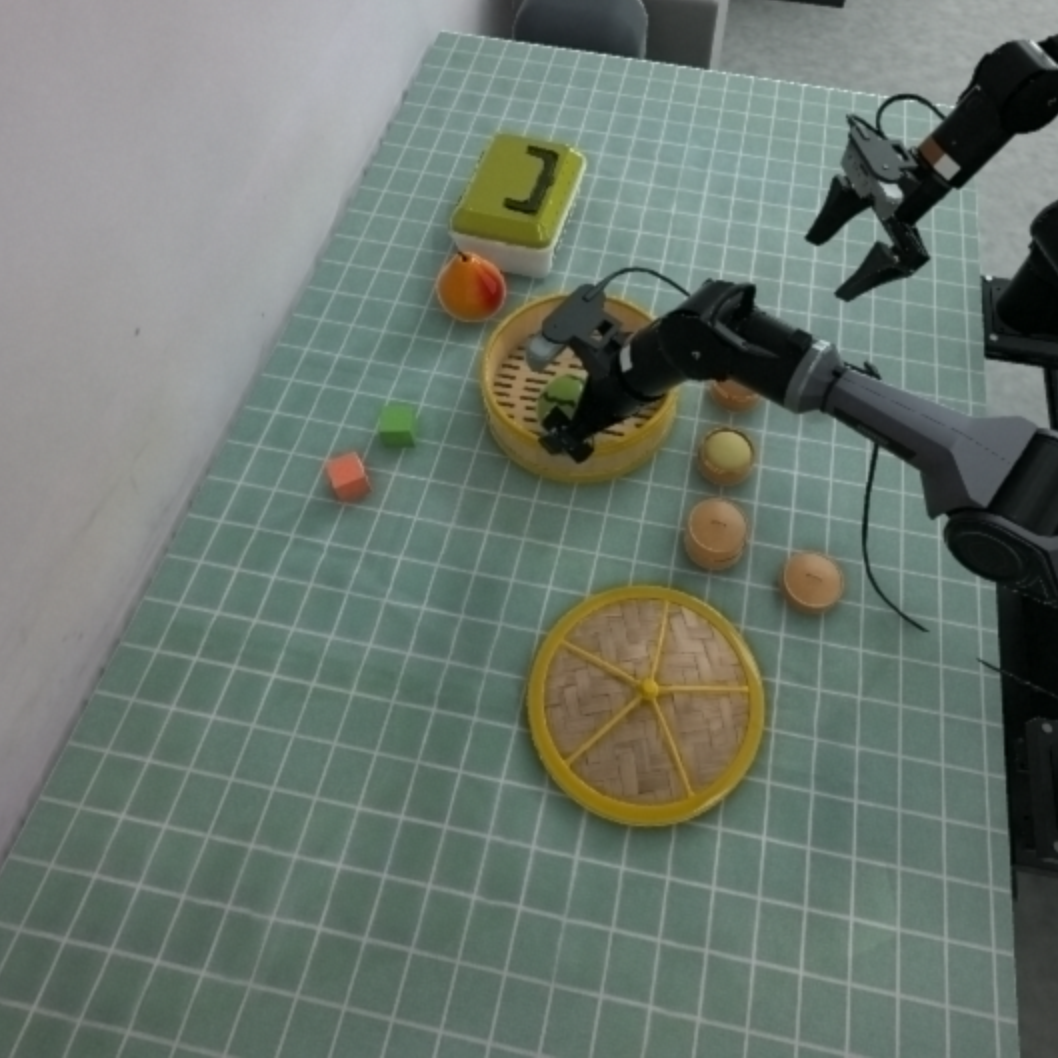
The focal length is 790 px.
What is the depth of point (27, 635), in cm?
65.8
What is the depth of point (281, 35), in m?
0.86
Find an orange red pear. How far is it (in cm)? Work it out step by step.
Pixel: (461, 291)
Opposite edges: (448, 266), (495, 313)
Span in pixels = √((495 − 448)² + (313 − 266)²) = 66 px
Physical span ≈ 7.8 cm
Distance from the camera = focal length × physical span / span in pixels = 790 × 7.8 / 66 = 93.4 cm
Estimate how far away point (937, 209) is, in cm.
109.8
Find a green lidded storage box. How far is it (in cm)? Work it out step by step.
Pixel: (523, 209)
Opposite edges: (470, 182), (569, 221)
Span in pixels = √((569 − 470)² + (221 − 182)²) = 106 px
Physical span ≈ 13.2 cm
Distance from the camera = focal length × physical span / span in pixels = 790 × 13.2 / 106 = 98.4 cm
